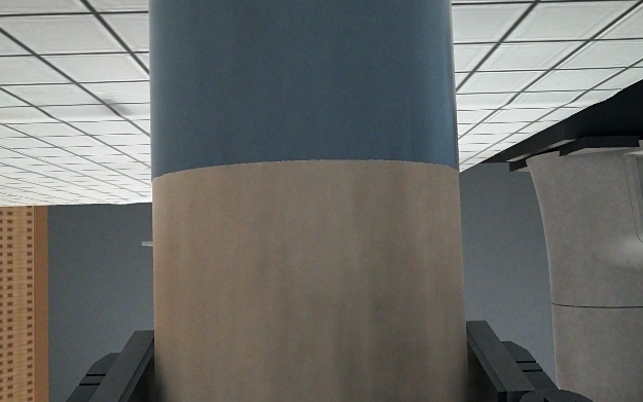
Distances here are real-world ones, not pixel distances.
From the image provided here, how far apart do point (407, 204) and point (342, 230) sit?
0.013m

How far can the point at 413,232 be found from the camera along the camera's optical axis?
0.120 metres

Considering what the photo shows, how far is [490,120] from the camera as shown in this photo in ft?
1.536

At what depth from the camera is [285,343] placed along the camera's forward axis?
112 millimetres

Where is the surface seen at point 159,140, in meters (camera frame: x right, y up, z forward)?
(-0.030, 0.011, 0.129)

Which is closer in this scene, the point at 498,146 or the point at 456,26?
the point at 456,26

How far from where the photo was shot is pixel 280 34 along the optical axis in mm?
116

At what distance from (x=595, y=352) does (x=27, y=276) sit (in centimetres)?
122.3

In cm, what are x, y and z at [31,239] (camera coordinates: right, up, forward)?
(-62.4, -8.2, 148.2)

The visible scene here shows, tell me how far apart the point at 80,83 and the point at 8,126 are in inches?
5.09

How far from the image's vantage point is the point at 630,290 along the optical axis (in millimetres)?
594

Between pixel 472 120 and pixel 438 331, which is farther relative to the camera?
pixel 472 120

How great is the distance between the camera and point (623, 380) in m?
0.589

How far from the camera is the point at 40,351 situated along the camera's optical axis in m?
1.481

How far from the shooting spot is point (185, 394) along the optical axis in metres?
0.120

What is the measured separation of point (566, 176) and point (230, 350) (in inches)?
21.84

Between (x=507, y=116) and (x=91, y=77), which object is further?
(x=507, y=116)

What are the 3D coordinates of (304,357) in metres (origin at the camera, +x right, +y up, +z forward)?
(-0.003, -0.025, 0.112)

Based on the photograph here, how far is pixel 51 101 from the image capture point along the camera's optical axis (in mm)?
365

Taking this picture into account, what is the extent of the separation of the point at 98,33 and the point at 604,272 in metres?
0.493

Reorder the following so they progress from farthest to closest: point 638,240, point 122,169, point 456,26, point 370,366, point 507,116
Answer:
1. point 122,169
2. point 638,240
3. point 507,116
4. point 456,26
5. point 370,366

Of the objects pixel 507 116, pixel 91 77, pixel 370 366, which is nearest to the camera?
pixel 370 366
